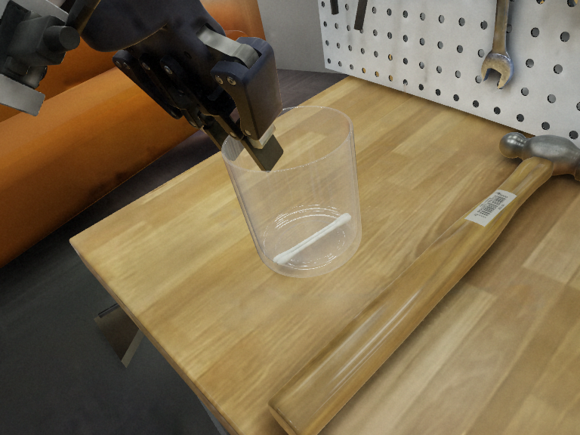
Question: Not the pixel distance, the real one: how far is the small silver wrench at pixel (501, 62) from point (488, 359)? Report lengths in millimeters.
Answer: About 272 millimetres.

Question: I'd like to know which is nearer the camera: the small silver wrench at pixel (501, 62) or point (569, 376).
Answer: Point (569, 376).

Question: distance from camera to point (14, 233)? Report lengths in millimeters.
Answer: About 1466 millimetres.

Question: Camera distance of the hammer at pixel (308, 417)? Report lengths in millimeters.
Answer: About 208 millimetres.

